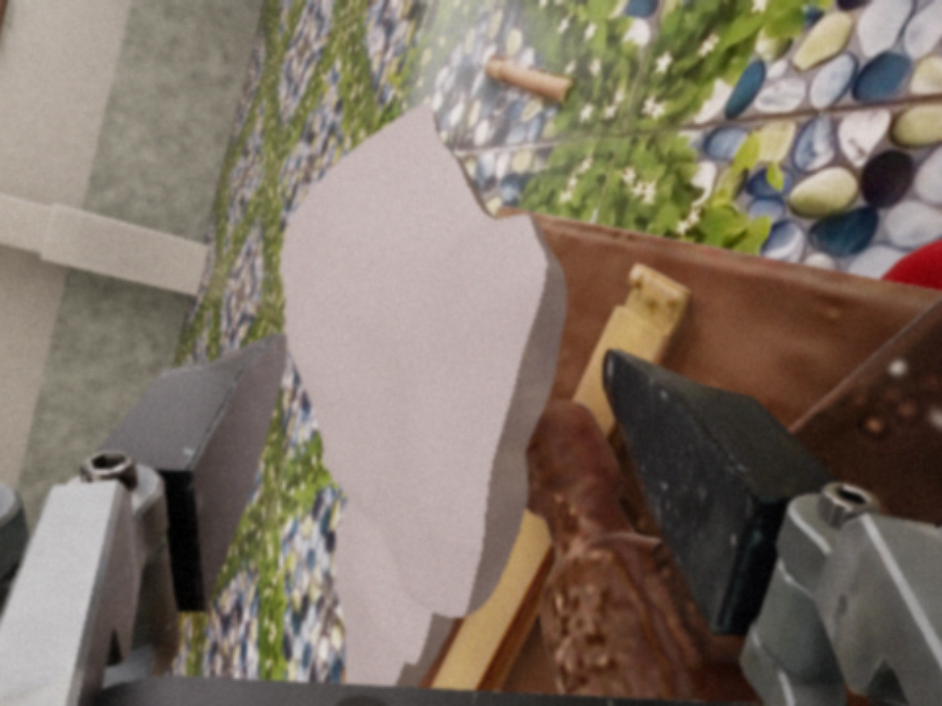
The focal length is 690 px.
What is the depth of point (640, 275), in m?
0.189
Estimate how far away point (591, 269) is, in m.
0.217
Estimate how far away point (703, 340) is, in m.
0.175
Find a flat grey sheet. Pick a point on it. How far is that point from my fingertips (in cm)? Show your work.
Where the fingertips would meet: pixel (444, 350), depth ≈ 13.7 cm
Flat grey sheet: pixel (393, 285), depth ≈ 15.9 cm
Ahead = object depth − fingertip depth = 15.9 − 13.7 = 2.2 cm
Right of the fingertips ≈ -1.1 cm
Down from the fingertips ≈ -1.5 cm
Total distance = √(ahead² + right² + down²) = √(2.2² + (-1.1)² + (-1.5)²) = 2.9 cm
